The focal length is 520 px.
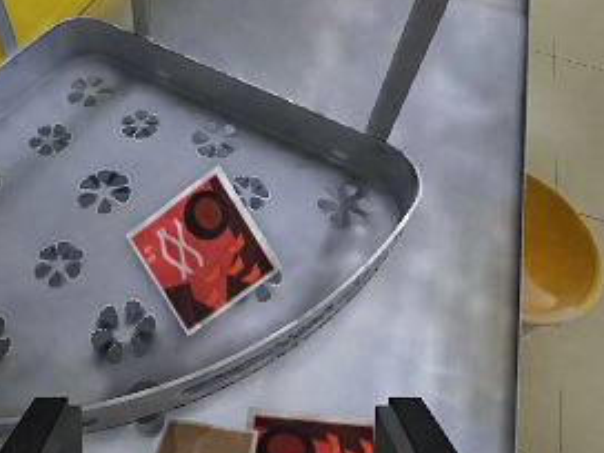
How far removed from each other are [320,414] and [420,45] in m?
0.174

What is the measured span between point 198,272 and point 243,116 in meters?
0.102

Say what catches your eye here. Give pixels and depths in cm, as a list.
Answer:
- red packet (212,274): 24.6 cm

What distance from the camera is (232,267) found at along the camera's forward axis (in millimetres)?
250

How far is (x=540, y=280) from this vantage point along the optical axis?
1.038 metres

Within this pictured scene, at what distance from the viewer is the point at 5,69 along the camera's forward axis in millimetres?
258

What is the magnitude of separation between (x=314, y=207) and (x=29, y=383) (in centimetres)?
15.3

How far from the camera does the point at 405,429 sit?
107mm

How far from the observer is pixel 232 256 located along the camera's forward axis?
25.3cm

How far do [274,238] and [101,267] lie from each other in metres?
0.085

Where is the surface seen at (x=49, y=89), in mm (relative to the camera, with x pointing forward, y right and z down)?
(289, -155, -83)

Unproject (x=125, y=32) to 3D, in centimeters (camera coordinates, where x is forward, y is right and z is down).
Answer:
(28.2, -10.6, -11.6)

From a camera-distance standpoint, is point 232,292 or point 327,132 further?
point 327,132

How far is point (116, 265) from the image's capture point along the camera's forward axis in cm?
24.5

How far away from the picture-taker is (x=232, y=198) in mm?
269

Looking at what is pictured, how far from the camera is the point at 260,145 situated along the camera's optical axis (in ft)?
0.966
